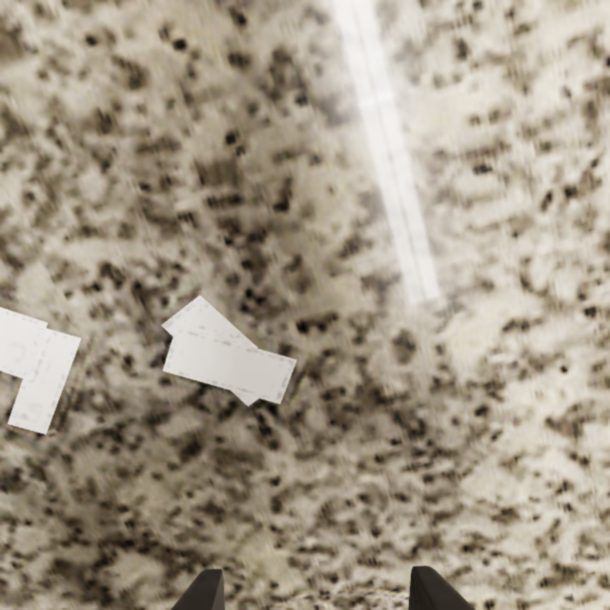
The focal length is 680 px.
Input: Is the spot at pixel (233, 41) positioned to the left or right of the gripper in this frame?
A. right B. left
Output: B
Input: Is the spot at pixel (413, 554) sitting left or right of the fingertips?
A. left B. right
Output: B
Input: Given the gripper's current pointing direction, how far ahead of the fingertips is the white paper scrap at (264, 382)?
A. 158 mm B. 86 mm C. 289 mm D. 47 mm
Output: D
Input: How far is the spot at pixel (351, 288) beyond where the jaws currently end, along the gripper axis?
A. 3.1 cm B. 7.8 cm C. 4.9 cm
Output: C
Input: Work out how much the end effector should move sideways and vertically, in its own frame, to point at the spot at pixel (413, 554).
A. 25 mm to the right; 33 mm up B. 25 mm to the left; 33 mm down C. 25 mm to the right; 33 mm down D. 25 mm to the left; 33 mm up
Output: C
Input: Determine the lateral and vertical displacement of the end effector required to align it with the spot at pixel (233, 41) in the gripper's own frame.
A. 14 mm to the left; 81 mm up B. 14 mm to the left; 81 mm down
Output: A
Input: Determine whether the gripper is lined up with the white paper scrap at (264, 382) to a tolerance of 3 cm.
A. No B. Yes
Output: B
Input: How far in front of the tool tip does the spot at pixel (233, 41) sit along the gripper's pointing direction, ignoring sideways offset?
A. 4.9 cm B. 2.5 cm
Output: A
